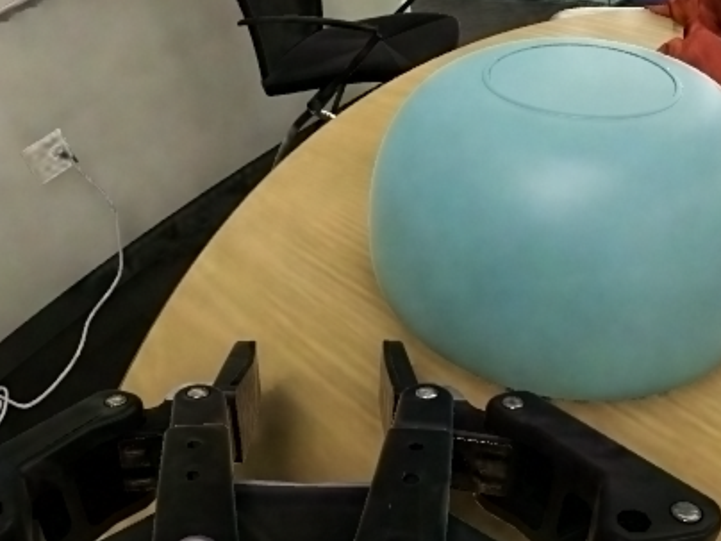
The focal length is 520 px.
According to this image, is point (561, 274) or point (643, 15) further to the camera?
point (643, 15)

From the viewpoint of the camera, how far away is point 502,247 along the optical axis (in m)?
0.134

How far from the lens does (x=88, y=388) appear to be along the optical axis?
3.807ft

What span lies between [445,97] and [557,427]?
112 mm

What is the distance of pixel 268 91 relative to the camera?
1.126m

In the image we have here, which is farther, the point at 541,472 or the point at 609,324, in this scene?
the point at 609,324

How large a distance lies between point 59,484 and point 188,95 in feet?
4.934

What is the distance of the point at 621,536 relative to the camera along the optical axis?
0.062m

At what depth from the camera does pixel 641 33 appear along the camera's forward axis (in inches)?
14.82

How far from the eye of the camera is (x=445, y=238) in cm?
14.6

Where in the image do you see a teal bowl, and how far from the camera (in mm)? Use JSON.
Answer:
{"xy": [609, 174], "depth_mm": 122}

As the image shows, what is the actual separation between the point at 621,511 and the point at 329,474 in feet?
0.307

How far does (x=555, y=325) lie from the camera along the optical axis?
0.434 feet

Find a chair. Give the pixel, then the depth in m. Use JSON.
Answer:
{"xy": [286, 36], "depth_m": 1.270}

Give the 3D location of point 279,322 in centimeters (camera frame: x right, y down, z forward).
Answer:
(-3.1, 2.0, 19.5)

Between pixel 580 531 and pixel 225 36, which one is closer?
pixel 580 531

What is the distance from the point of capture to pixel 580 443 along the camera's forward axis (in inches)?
3.51

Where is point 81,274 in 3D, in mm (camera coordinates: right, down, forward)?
(-805, 8, 1349)

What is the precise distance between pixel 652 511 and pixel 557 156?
0.092m
